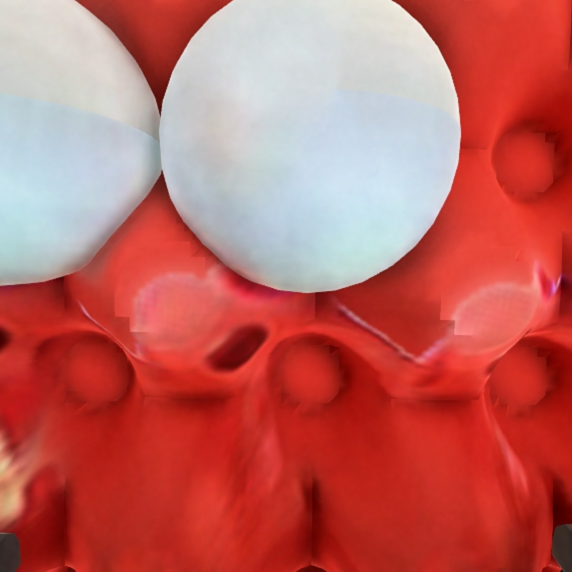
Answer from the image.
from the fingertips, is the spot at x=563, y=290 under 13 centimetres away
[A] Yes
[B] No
[A]

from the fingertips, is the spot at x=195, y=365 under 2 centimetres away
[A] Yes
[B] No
[B]

